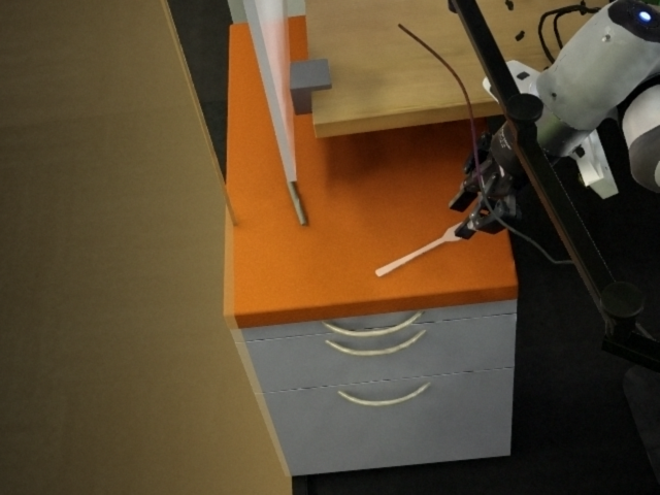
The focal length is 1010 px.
Query: In this picture, how far from the camera is the flat utensil at column 452, row 236, in meters?
Result: 1.35 m.
Query: In this picture, how far from the camera is point column 382, row 40, in meters?
Result: 1.37 m.
Query: In this picture, how far from the camera is point column 539, row 360, in meters?
Result: 1.85 m.
Query: In this picture, how far from the camera is point column 646, row 198, in meters?
Result: 2.04 m.
Query: In this picture, how far from the camera is point column 321, row 389, in meters?
Result: 1.50 m.
Query: In this picture, how far from the camera is point column 443, row 299, in meters?
Result: 1.31 m.
Query: Determine whether point column 272, row 142 or point column 607, row 378 is closer to the camera.
Result: Point column 272, row 142.
